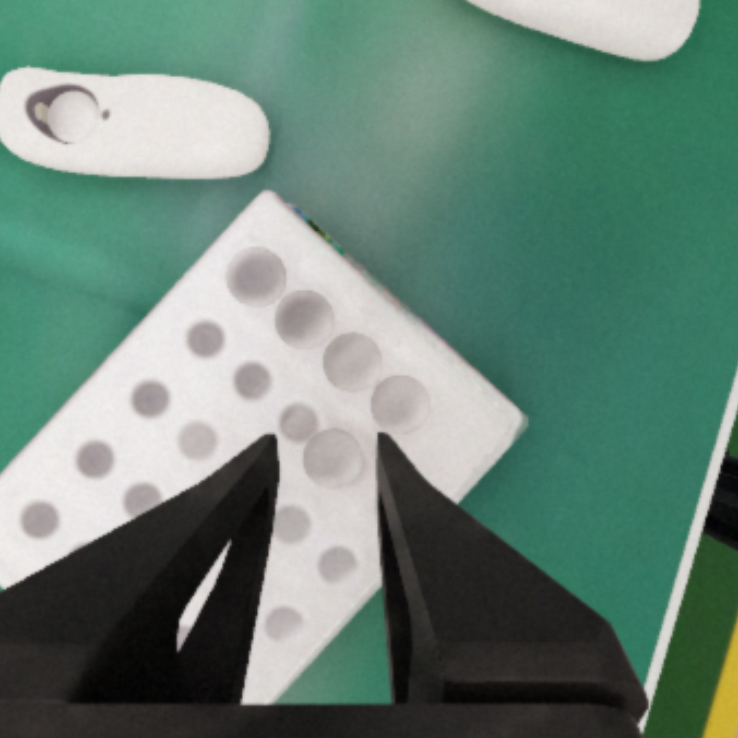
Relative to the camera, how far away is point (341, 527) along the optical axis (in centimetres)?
15.0

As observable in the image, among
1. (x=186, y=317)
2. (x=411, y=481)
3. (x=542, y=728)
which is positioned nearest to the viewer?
(x=542, y=728)

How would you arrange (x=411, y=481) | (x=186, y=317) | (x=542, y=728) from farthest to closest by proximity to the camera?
(x=186, y=317), (x=411, y=481), (x=542, y=728)

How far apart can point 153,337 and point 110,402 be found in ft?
0.09

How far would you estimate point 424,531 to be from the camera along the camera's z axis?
2.58 inches

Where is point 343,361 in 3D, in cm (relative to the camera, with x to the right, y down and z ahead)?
(-0.9, -0.3, 14.5)

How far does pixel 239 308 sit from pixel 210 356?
19 millimetres

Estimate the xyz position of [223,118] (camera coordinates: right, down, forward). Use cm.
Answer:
(-5.4, -9.2, 15.5)

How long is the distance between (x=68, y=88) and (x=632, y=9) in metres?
0.21

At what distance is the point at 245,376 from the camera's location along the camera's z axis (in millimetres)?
146

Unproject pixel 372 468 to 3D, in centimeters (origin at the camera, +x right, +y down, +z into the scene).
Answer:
(0.0, 3.3, 14.9)

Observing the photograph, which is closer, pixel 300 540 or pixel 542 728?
pixel 542 728

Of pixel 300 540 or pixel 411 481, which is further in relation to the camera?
pixel 300 540

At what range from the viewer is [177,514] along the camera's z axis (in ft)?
0.23

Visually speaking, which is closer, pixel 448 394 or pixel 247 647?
pixel 247 647

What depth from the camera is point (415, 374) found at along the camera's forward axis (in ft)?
0.49

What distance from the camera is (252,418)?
0.15 metres

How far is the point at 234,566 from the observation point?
0.10m

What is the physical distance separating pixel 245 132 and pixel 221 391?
9.6 centimetres

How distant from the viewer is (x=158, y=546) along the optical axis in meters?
0.06

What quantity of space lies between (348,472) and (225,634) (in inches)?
2.49

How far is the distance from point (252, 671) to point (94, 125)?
0.674 ft

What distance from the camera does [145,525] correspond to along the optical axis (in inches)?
2.62
